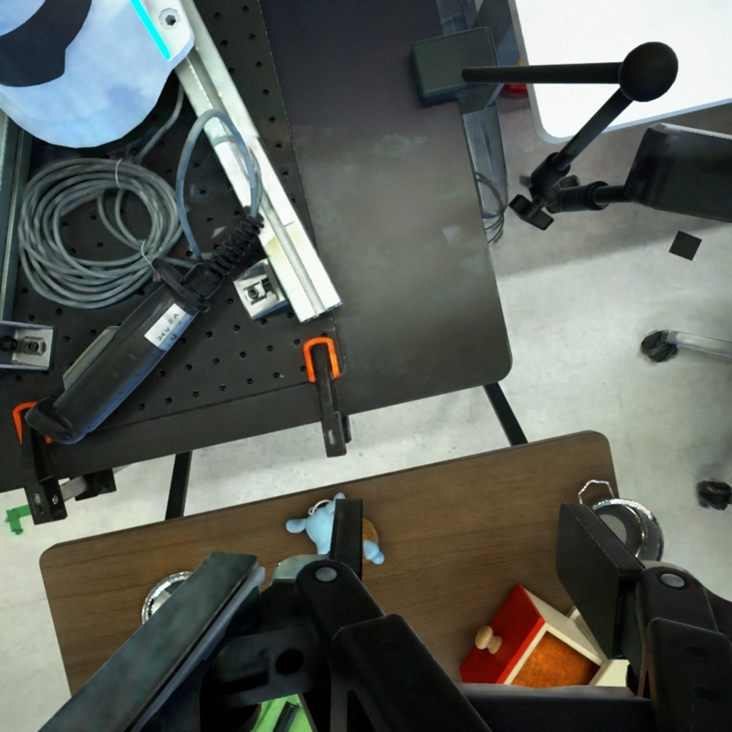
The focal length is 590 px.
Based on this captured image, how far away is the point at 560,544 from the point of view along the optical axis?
0.16m

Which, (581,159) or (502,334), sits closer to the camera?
(502,334)

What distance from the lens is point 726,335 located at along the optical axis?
4.398ft

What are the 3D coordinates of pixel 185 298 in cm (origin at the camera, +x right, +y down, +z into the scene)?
(-14.9, -5.6, 48.5)

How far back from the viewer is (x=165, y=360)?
537mm

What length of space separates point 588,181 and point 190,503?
1154 millimetres

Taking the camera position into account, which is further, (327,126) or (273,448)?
(273,448)

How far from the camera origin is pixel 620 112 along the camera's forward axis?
0.40 metres

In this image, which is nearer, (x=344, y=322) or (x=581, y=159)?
(x=344, y=322)

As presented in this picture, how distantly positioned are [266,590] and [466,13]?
140.5 cm

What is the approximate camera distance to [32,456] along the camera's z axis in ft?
1.67

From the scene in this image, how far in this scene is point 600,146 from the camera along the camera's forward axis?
4.304ft

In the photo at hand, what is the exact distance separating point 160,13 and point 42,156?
17.1 centimetres

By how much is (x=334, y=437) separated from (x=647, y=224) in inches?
43.89

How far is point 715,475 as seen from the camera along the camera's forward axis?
4.452ft

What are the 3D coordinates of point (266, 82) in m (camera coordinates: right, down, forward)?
(-0.089, -0.255, 0.529)

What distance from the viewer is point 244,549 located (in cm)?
63.5
